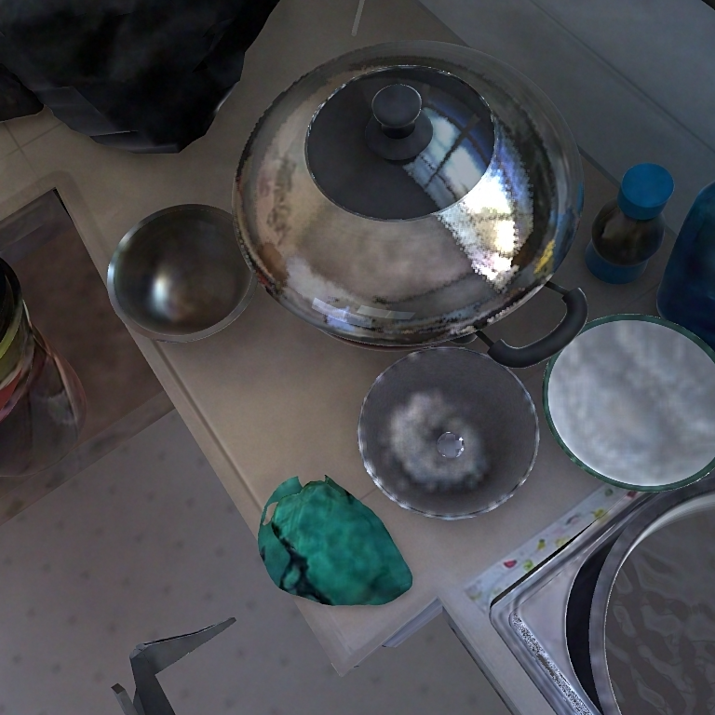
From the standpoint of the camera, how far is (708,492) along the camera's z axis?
738 mm

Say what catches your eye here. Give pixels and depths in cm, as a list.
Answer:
- small steel bowl (181, 283): 90.3 cm
- small dark bottle (608, 262): 80.1 cm
- green cloth (310, 544): 73.7 cm
- large steel domed lid (419, 175): 61.7 cm
- silver bowl (482, 450): 77.6 cm

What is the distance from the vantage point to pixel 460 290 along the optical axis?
2.004 ft

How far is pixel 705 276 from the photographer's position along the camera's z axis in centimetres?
69.6

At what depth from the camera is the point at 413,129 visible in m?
0.622

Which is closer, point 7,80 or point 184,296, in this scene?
point 184,296

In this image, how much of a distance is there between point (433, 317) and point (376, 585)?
292 mm

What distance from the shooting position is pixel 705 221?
65.6 cm

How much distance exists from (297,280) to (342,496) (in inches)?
10.26

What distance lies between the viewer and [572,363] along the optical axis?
760 millimetres

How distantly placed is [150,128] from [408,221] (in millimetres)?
421

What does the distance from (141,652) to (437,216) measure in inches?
16.35

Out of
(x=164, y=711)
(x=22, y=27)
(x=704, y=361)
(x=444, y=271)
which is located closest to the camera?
(x=164, y=711)

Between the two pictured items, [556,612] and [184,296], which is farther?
[184,296]

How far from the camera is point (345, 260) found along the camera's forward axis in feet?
2.025

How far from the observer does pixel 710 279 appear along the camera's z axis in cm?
69.1

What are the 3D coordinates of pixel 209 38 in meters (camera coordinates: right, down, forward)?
(-0.184, -0.398, 0.889)

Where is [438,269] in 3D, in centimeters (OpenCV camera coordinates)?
(6.9, -7.5, 60.7)
